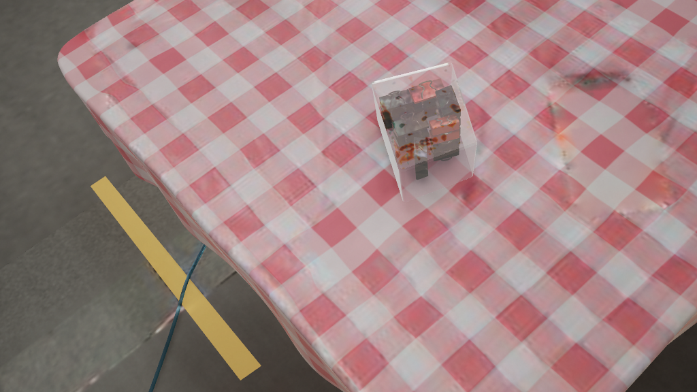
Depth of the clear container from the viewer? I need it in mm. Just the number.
627
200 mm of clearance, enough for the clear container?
Yes.
